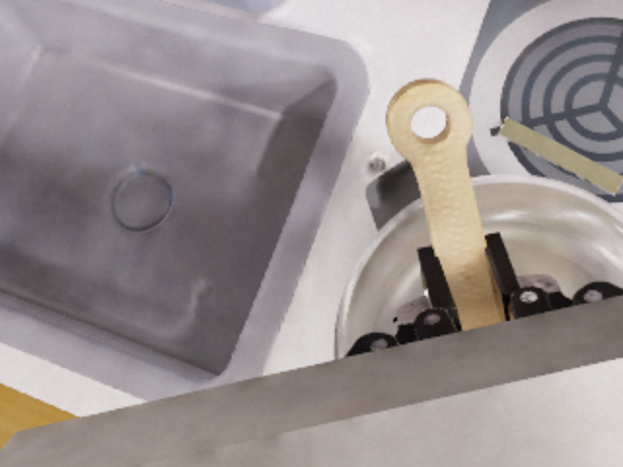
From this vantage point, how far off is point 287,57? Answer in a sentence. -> Point 287,57 sits about 41.1cm away.
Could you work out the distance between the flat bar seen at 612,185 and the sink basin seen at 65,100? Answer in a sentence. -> I'd say 32.6cm.
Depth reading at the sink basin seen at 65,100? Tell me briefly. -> Close to 51.8cm.
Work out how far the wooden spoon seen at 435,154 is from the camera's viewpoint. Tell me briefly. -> Looks like 27.2cm.
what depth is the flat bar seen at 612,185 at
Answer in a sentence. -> The flat bar seen at 612,185 sits about 35.9cm away.
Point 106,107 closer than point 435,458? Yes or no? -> No
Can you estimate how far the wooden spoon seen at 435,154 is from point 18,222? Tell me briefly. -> About 31.2cm, straight-line.
